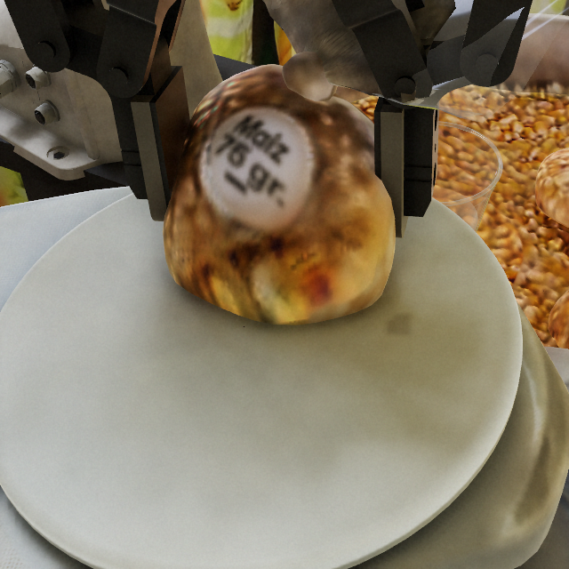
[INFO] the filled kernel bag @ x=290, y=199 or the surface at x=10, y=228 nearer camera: filled kernel bag @ x=290, y=199
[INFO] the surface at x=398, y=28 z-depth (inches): 9
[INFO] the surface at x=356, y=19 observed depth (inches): 9
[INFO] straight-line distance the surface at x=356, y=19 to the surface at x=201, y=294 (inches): 3
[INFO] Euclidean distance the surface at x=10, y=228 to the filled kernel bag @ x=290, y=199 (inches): 5
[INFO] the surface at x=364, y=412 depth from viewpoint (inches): 9
